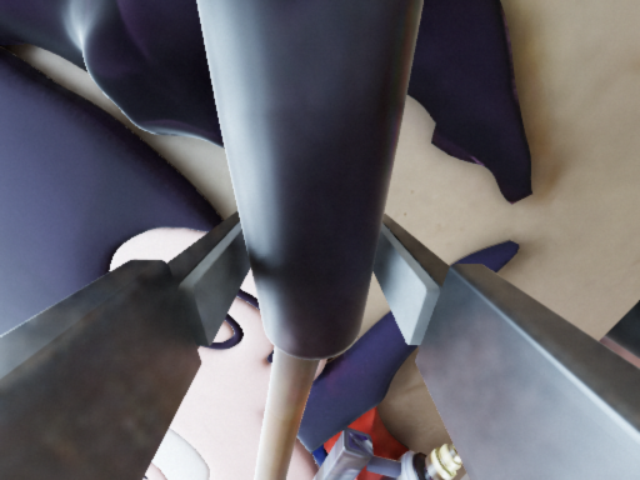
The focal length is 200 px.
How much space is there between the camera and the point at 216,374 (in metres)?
0.26

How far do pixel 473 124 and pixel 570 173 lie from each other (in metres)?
0.10

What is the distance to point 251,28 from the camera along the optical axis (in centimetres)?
3.2

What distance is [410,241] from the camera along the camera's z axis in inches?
2.37

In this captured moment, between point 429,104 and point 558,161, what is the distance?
0.12 meters

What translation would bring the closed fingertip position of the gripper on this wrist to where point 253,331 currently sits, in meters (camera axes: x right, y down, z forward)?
(-0.075, 0.111, 0.148)

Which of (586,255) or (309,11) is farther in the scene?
(586,255)

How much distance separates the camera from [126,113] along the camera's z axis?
0.505 feet

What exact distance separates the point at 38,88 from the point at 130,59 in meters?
0.14

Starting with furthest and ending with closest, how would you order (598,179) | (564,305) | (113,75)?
(564,305) → (598,179) → (113,75)

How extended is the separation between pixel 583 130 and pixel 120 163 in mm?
385

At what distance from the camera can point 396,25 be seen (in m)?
0.03

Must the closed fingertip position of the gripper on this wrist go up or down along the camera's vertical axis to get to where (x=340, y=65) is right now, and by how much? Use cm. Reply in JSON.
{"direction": "up", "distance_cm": 2.6}

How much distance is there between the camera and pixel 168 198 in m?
0.19

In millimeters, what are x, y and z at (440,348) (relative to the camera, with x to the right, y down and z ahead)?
(25, 22, 41)

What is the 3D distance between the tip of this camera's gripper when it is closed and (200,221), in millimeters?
162

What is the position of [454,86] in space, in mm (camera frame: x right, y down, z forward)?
(90, -103, 135)

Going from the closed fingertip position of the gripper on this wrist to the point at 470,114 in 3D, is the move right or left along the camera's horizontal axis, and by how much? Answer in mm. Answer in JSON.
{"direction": "right", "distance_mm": 109}

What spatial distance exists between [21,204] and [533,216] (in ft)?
1.66

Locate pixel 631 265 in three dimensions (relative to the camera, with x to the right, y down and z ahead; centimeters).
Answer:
(27.5, 2.3, 17.7)

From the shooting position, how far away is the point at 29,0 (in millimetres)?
153

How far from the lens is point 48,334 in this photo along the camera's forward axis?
0.02 metres

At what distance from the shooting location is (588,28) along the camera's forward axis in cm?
13.4

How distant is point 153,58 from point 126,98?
0.04 metres

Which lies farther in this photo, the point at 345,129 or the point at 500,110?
the point at 500,110

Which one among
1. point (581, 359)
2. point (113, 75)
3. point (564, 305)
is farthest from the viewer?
point (564, 305)

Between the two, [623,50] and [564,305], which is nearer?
[623,50]
